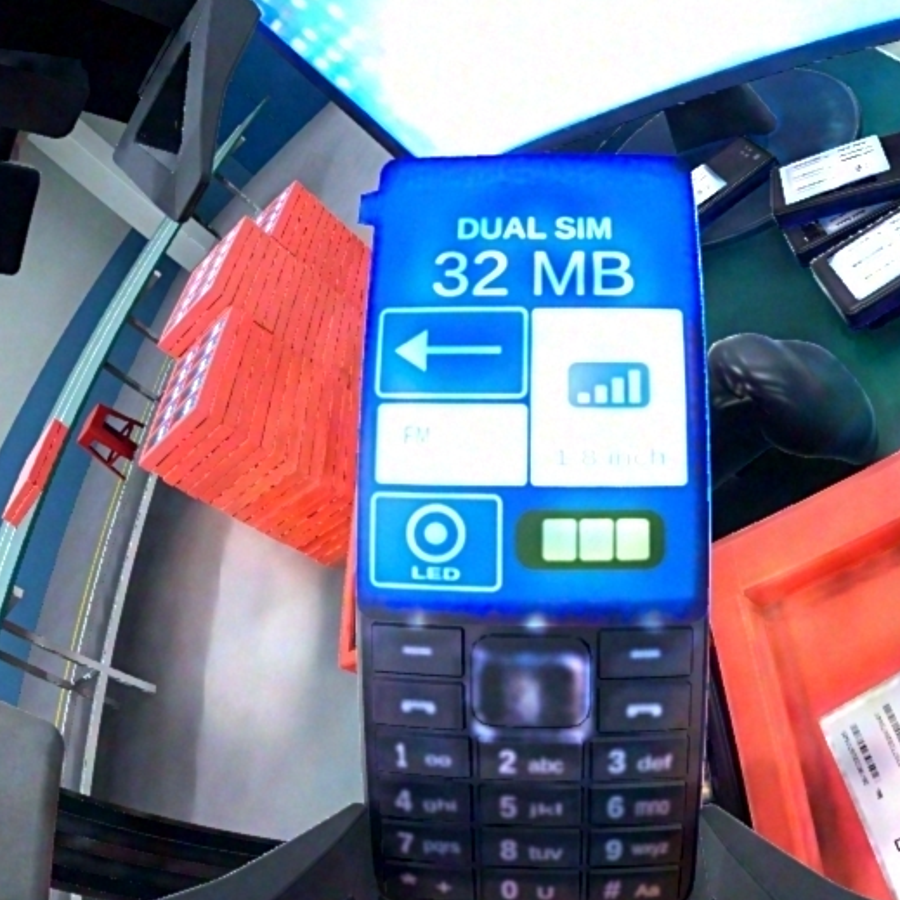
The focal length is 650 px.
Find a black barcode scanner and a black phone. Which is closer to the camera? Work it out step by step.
Black barcode scanner: at (788, 408), depth: about 23.8 cm
Black phone: at (543, 593), depth: about 8.0 cm
Compare the depths: 8.0 < 23.8
Answer: black phone
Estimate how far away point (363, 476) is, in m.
0.083
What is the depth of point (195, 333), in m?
1.637
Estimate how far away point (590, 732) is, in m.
0.077
